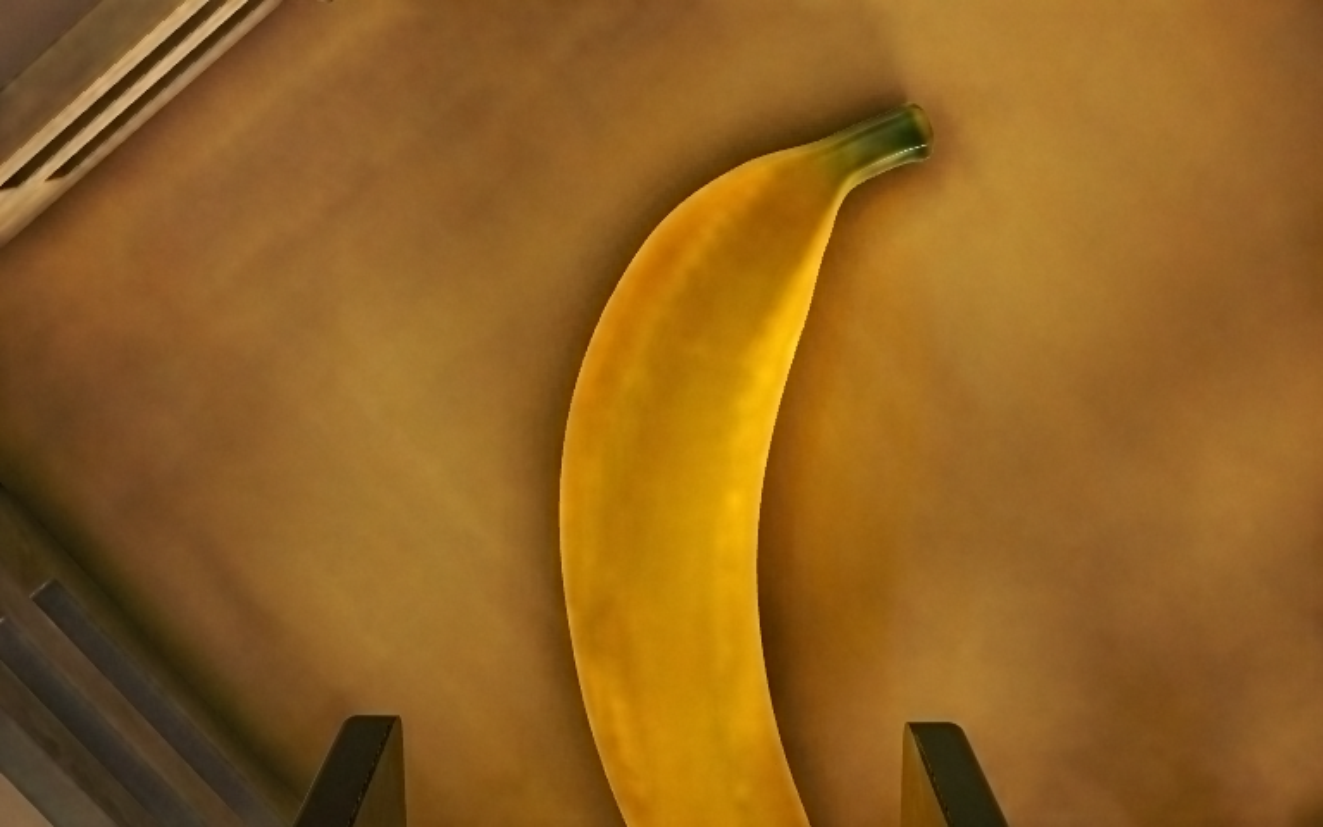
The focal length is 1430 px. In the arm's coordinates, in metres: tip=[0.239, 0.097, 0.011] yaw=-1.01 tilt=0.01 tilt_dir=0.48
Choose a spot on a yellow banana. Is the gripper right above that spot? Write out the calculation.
Yellow banana: pixel (700, 691)
Where the gripper would land: (656, 583)
Gap right in the image: about 0.007 m
Gap up in the image: about -0.020 m
Image right, in the arm's axes = (cos(yaw), sin(yaw)) = (cos(-1.01), sin(-1.01)) = (0.532, -0.847)
Image up, in the arm's axes = (-sin(yaw), cos(yaw)) = (0.847, 0.532)
Move = gap right * image right + gap up * image up = 0.007 * (0.532, -0.847) + (-0.020) * (0.847, 0.532) = (-0.013, -0.017) m
Goal = tip + move = (0.239, 0.097) + (-0.013, -0.017) = (0.226, 0.080) m
Distance to move = sqrt((-0.013)^2 + (-0.017)^2) = 0.021 m
Lined up (within 0.02 m)? 0.021 >= 0.02, so no
